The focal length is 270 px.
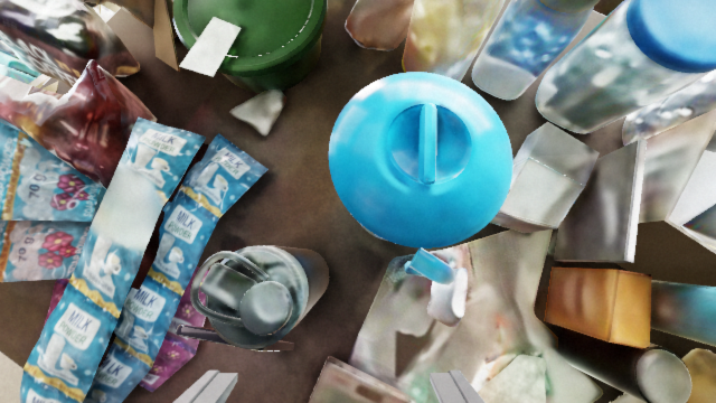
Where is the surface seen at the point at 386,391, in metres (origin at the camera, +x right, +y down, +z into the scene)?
(0.034, 0.224, 0.320)

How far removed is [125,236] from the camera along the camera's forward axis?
0.975 ft

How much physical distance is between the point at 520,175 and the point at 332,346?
32.2cm

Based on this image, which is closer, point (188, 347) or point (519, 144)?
point (188, 347)

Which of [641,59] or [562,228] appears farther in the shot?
[562,228]

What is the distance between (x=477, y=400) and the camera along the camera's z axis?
0.091 m

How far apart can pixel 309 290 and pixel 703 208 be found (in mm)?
361

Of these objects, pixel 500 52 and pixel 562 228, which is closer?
pixel 500 52

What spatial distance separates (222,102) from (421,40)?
11.80 inches

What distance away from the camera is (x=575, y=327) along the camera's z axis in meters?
0.301

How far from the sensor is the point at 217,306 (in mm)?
192

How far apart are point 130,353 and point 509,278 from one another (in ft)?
1.565

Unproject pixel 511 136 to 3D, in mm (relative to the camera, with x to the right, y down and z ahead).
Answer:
(226, -96, 398)

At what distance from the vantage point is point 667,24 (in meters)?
0.246

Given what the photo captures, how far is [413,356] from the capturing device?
1.127 ft

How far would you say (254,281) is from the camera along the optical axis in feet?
0.626

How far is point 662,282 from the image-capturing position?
281mm
